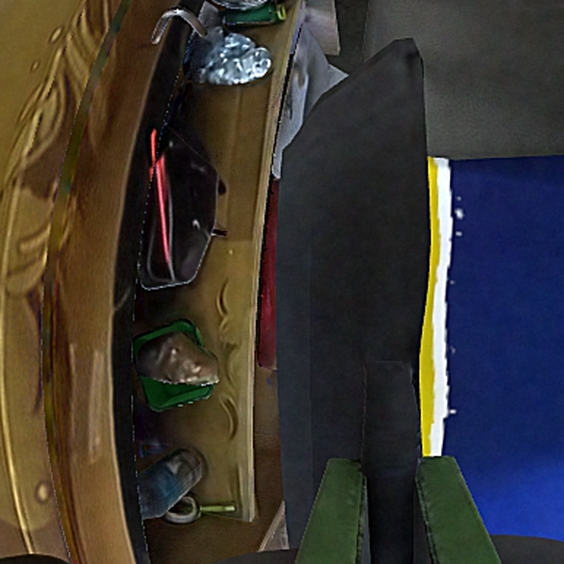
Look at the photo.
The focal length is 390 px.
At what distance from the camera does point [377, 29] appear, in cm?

22.4 centimetres

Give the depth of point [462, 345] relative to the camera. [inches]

7.7 inches

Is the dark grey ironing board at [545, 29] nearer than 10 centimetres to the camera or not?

no

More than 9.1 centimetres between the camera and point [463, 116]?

yes

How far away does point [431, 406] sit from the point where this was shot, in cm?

19.6 centimetres

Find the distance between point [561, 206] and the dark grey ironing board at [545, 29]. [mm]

144 millimetres

